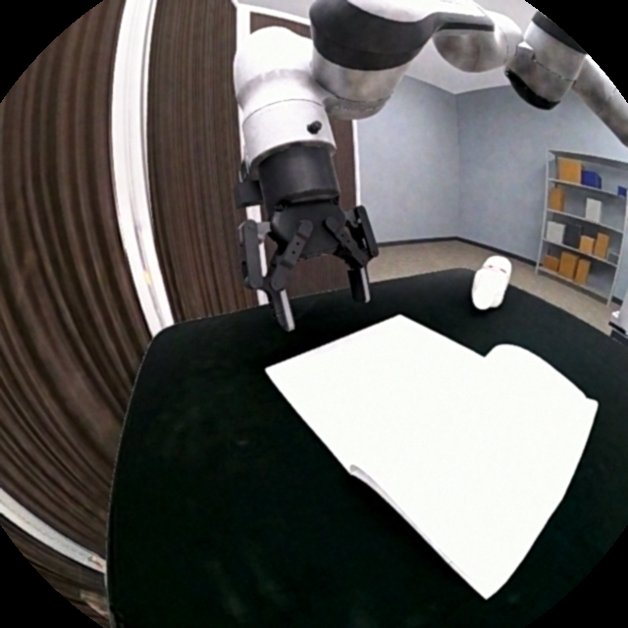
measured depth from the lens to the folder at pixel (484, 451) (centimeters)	13.6
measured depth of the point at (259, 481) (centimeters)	16.2
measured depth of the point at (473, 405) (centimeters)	16.9
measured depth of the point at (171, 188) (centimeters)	41.4
